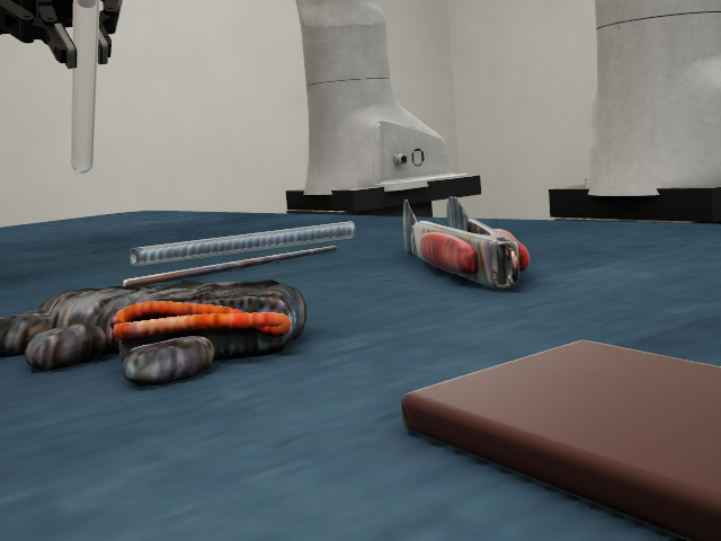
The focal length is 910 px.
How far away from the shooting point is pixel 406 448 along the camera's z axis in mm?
237

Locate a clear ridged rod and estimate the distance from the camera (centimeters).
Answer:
[150, 251], 69.9 centimeters

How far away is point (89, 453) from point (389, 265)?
1.142ft

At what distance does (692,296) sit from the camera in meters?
0.401

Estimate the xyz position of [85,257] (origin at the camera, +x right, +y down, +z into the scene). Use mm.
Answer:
(-245, -12, 806)

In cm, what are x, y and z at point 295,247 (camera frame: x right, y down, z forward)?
(-5.3, -1.9, 74.0)

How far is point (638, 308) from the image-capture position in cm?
38.7

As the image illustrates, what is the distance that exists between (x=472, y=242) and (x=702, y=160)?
0.326m

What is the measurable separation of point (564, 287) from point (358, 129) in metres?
0.712

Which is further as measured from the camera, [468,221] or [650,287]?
[468,221]

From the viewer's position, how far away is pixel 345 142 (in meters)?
1.134

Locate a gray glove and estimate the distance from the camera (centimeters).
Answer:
[211, 315], 35.1 centimeters

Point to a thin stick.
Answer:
[171,276]

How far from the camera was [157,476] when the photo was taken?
232 mm

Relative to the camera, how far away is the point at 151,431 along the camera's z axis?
0.890 feet

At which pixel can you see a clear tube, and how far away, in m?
[88,79], 0.790 m

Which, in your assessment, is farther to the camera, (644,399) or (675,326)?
(675,326)

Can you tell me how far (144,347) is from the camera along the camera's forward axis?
336 mm

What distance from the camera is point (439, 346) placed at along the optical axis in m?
0.348

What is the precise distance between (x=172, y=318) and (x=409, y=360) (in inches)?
3.67

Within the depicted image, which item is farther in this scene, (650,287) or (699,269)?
(699,269)
